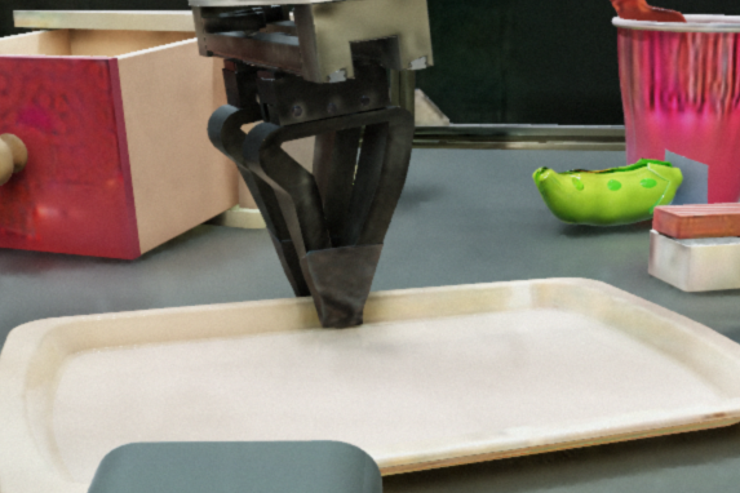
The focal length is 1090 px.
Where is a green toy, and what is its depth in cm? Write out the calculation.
Position in the image: (624, 190)
Edge pixels: (610, 173), (613, 225)
Span in pixels = √((613 - 610)² + (225 - 173)²) = 52 px
Physical span ≈ 2.8 cm
Depth = focal length × physical span / span in pixels = 1090 × 2.8 / 52 = 58.7 cm
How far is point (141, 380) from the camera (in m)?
0.336
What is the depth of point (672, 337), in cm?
36.8
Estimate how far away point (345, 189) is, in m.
0.399
